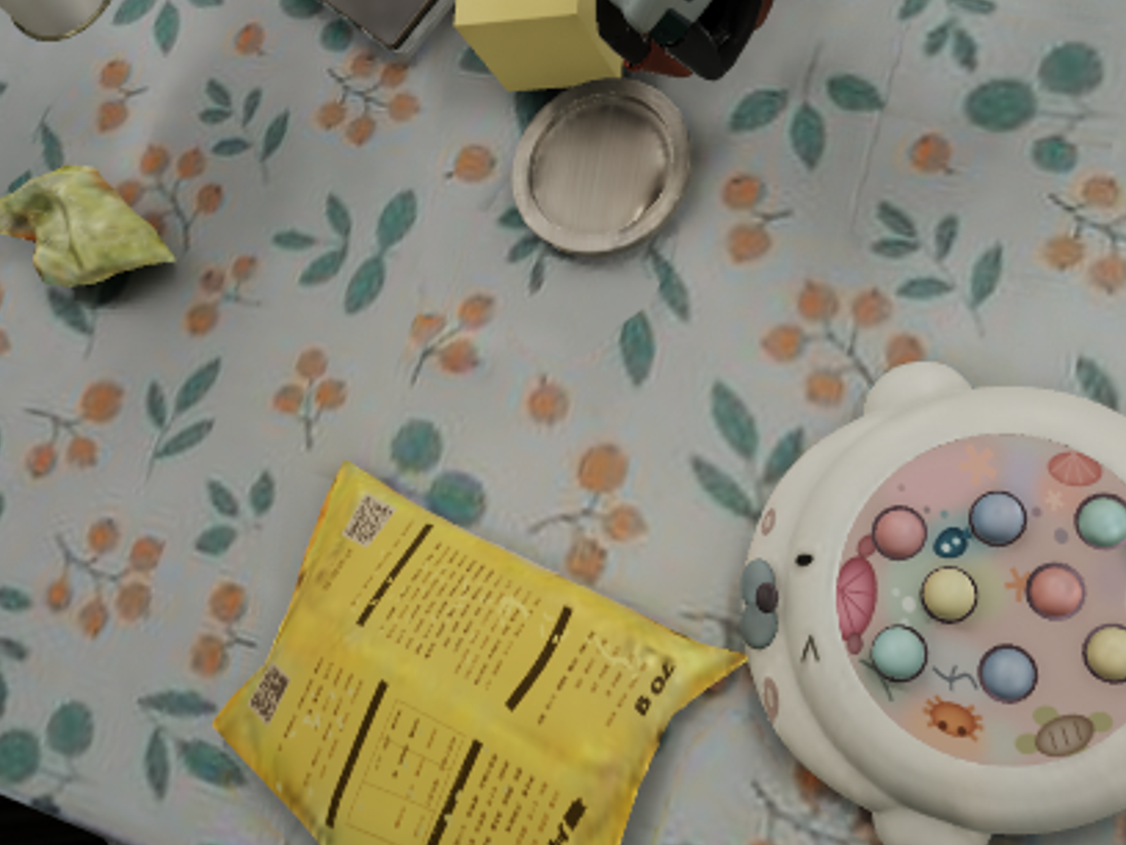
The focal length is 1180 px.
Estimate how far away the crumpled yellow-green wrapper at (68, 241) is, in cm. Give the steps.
Physical size ≈ 6.7 cm
Edges: (37, 272), (117, 193)
Size in the image = √((117 − 37)² + (272 − 193)²) = 112 px
Depth = focal length × physical size / size in the image = 1180 × 6.7 / 112 = 70.6 cm
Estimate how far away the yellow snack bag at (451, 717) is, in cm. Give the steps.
Physical size ≈ 20.2 cm
Edges: (279, 631), (631, 808)
Size in the image = √((631 − 279)² + (808 − 631)²) = 394 px
Depth = focal length × physical size / size in the image = 1180 × 20.2 / 394 = 60.5 cm
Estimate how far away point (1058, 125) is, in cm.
59.9
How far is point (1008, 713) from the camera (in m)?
0.496
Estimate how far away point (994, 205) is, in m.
0.598
